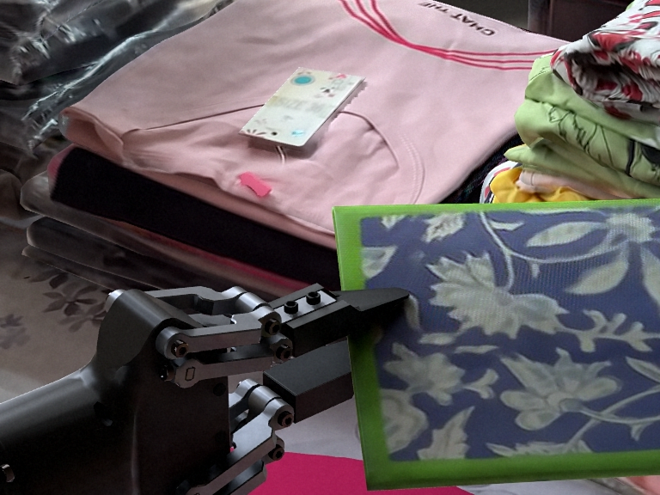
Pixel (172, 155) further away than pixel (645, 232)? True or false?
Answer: true
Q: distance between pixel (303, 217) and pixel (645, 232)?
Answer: roughly 1.4 feet
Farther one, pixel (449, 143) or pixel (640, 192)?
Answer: pixel (449, 143)
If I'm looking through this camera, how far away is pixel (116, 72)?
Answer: roughly 4.4 feet
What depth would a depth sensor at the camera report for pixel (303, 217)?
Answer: roughly 4.0 feet
